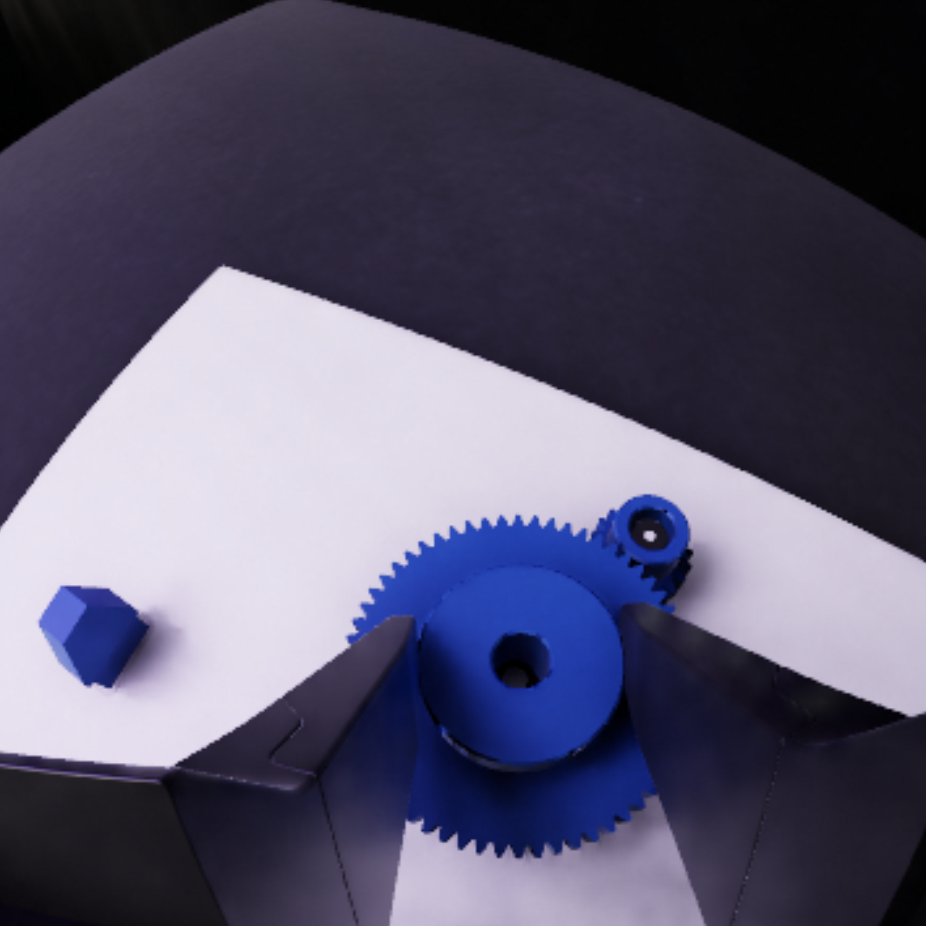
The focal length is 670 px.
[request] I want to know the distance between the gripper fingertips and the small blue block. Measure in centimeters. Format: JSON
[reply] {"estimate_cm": 8.5}
